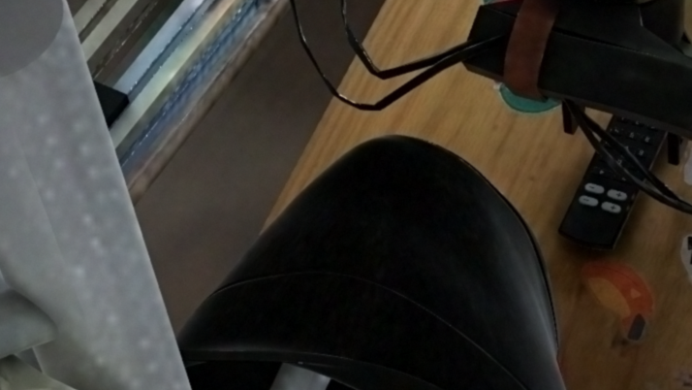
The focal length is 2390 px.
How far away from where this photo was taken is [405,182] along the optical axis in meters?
0.811

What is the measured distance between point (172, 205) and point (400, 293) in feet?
6.626

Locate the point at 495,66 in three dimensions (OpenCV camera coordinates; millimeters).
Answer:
(84, -72, 1335)

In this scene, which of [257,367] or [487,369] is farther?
[257,367]

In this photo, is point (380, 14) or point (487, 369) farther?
point (380, 14)

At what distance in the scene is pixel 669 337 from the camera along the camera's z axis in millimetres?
1440

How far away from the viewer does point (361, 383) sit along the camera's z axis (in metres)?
0.732

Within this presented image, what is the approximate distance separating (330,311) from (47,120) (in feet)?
0.703

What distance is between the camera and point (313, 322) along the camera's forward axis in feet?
2.518

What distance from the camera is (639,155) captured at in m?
1.504

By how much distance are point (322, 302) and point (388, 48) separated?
33.40 inches

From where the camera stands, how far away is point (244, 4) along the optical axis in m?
1.921

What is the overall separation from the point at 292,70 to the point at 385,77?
4.939 ft

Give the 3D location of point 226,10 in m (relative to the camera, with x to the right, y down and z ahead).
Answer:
(-0.095, -0.146, 1.887)

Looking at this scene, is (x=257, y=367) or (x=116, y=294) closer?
(x=116, y=294)

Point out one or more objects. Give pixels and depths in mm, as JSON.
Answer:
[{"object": "coat stand", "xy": [16, 151], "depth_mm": 576}]

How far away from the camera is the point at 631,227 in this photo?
1492 millimetres

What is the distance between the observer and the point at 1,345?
62.3 cm
